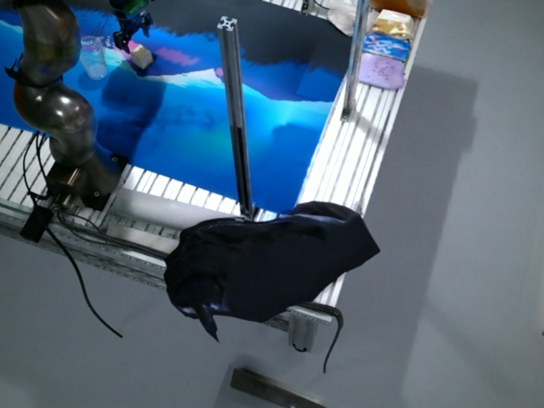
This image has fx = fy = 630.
depth reading for the clear cup located at (97, 67) = 2.11 metres
front-most of the blue packet located at (381, 48), the flat off-white strip located at (125, 233) = the flat off-white strip
depth offset the beige cube block located at (140, 54) relative to the spot at pixel (234, 293) = 0.39 metres
est. distance the blue packet located at (381, 48) to the clear cup located at (97, 67) = 0.96 metres
the spot at pixel (121, 136) distance from viewpoint = 2.06 metres
more remote of the spot at pixel (175, 108) and the black cloth jacket located at (335, 241) = the spot at pixel (175, 108)
farther item, the spot at pixel (292, 301) vs the spot at pixel (277, 138) = the spot at pixel (277, 138)
the rolled white sheet located at (159, 213) distance to camera = 1.87 metres
